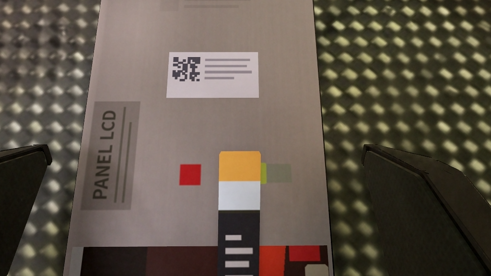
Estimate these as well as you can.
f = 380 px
The spot at pixel column 66, row 70 sideways from the fingers: how far? 4.7 cm left
Is the spot at pixel column 327, row 141 inside 2.1 cm of the manipulator's finger tips? Return a boolean. false
For a straight-on approach to the spot at pixel column 410, row 53, what lateral and vertical repositioning does the gripper need first? 6.5 cm right, 1.4 cm up
Tool tip moves 5.6 cm along its heading. Still short of the spot at pixel column 410, row 53 afterwards? Return a boolean. false
What vertical correction in the tool frame aligns the tool tip with the spot at pixel column 66, row 70? 1.1 cm up
